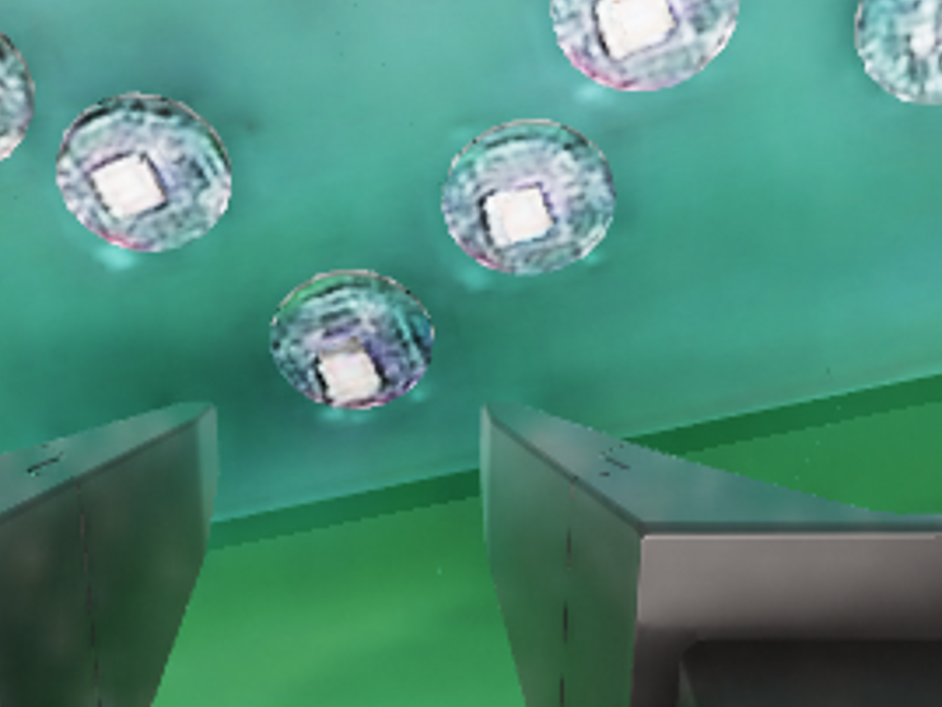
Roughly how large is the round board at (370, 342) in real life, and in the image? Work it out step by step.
Physical span ≈ 2.1 cm
Endpoints: (273, 323), (430, 354)
Span in the image = sqrt((430 - 273)^2 + (354 - 323)^2) = 160 px
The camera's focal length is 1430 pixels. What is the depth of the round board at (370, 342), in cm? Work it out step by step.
Distance = focal length * physical span / span in the image = 1430 * 2.1 / 160 = 18.8 cm
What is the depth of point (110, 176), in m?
0.173
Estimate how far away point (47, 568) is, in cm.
11.6
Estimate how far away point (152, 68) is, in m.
0.170
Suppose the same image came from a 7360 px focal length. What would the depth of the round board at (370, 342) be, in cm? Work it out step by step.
Distance = focal length * physical span / span in the image = 7360 * 2.1 / 160 = 96.6 cm
